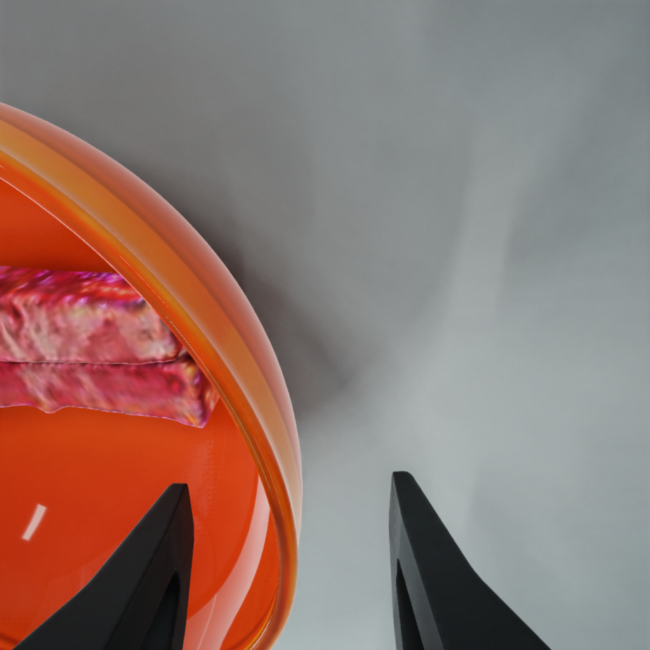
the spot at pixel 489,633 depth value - 8.9 cm.
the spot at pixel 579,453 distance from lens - 17.0 cm.
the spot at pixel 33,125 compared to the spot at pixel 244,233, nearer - The spot at pixel 33,125.
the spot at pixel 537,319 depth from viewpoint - 15.5 cm.
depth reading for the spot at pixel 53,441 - 21.3 cm.
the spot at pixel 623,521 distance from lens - 17.6 cm.
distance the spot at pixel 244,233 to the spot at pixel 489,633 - 10.4 cm.
